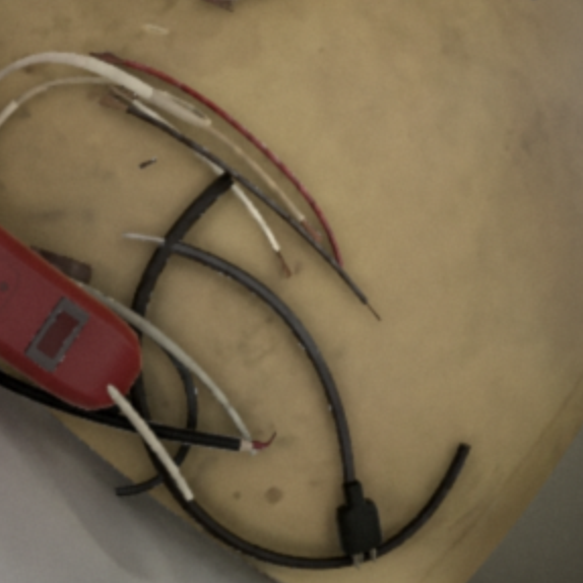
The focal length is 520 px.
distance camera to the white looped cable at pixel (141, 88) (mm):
223
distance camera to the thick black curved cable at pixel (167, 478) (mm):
288
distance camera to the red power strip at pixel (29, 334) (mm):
218
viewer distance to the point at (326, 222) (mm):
311
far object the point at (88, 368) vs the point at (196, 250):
point at (196, 250)
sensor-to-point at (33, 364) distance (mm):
220
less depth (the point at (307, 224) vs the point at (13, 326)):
point at (13, 326)
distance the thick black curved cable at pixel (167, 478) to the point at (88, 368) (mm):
94
